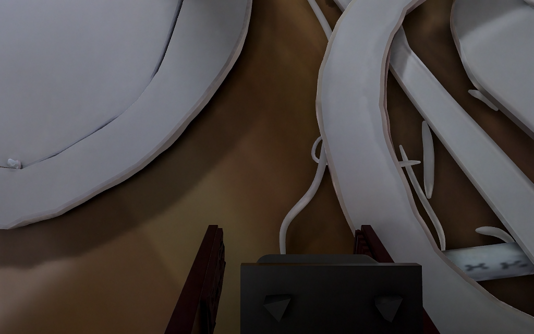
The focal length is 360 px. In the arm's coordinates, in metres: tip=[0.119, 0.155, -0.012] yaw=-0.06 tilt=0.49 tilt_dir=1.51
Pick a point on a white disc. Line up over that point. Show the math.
White disc: pixel (57, 192)
Where the gripper would land: (284, 241)
Gap right in the image ≈ -0.123 m
Gap up in the image ≈ 0.027 m
Image right, in the arm's axes = (cos(yaw), sin(yaw)) = (cos(-0.06), sin(-0.06)) = (0.998, -0.060)
Image up, in the arm's axes = (-sin(yaw), cos(yaw)) = (0.060, 0.998)
Move = gap right × image right + gap up × image up = -0.123 × (0.998, -0.060) + 0.027 × (0.060, 0.998) = (-0.121, 0.034) m
Target = tip + move = (0.119, 0.155) + (-0.121, 0.034) = (-0.002, 0.189) m
Length of the move = √((-0.121)² + 0.034²) = 0.126 m
Lined up to begin with (within 0.02 m)? 0.126 ≥ 0.02, so no
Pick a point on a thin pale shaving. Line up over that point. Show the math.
Thin pale shaving: pixel (429, 189)
Where the gripper would land: (284, 241)
Gap right in the image ≈ 0.079 m
Gap up in the image ≈ 0.028 m
Image right, in the arm's axes = (cos(yaw), sin(yaw)) = (cos(-0.06), sin(-0.06)) = (0.998, -0.060)
Image up, in the arm's axes = (-sin(yaw), cos(yaw)) = (0.060, 0.998)
Move = gap right × image right + gap up × image up = 0.079 × (0.998, -0.060) + 0.028 × (0.060, 0.998) = (0.081, 0.023) m
Target = tip + move = (0.119, 0.155) + (0.081, 0.023) = (0.200, 0.178) m
Length of the move = √(0.081² + 0.023²) = 0.084 m
Lined up to begin with (within 0.02 m)? 0.084 ≥ 0.02, so no
